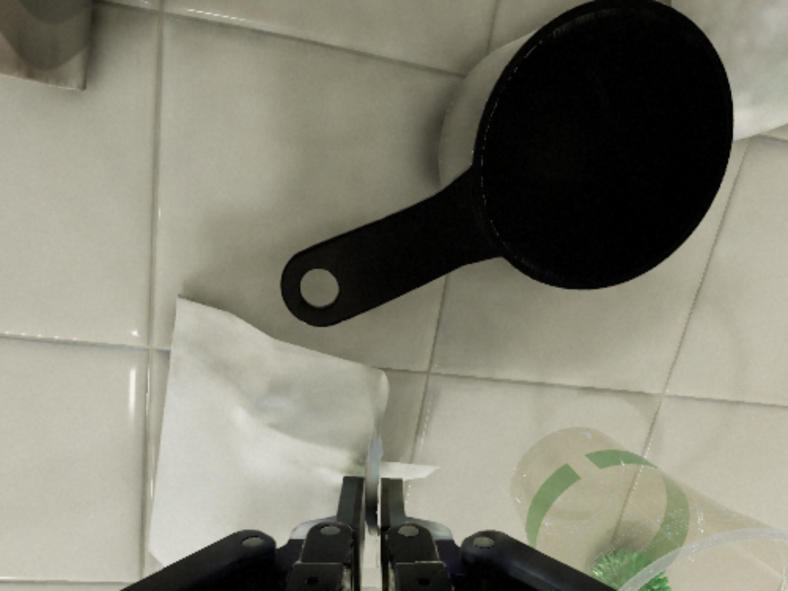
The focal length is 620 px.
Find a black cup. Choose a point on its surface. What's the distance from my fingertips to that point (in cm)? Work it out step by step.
Where the fingertips would meet: pixel (373, 506), depth ≈ 20.3 cm
Black cup: pixel (526, 139), depth ≈ 22.6 cm
Ahead = object depth − fingertip depth = 22.6 − 20.3 = 2.3 cm
Right of the fingertips ≈ 5.6 cm
Down from the fingertips ≈ -13.0 cm
Total distance = √(ahead² + right² + down²) = √(2.3² + 5.6² + (-13.0)²) = 14.3 cm
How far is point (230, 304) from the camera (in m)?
0.233
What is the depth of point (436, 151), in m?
0.225
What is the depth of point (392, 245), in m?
0.175
